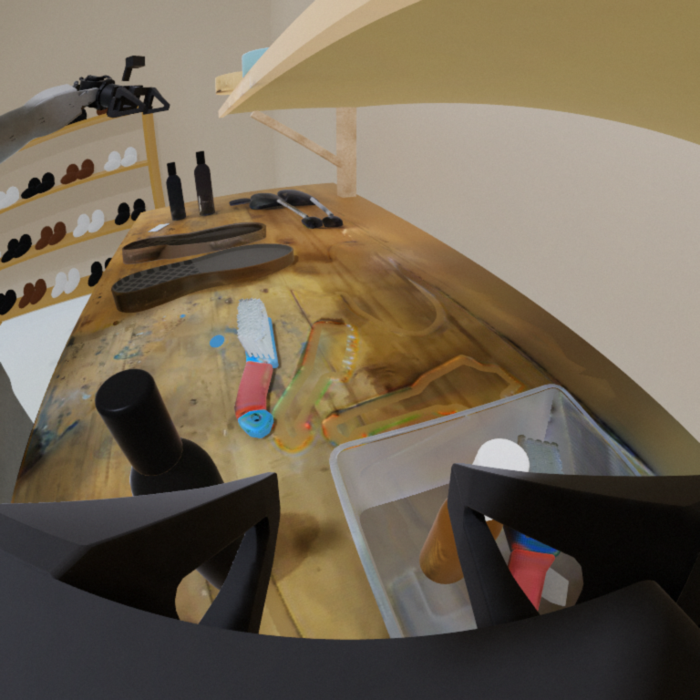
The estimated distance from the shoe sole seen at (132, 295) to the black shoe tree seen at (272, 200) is 51.9 cm.
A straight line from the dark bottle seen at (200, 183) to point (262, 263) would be 44.5 cm long.
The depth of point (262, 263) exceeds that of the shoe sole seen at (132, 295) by 7.5 cm.
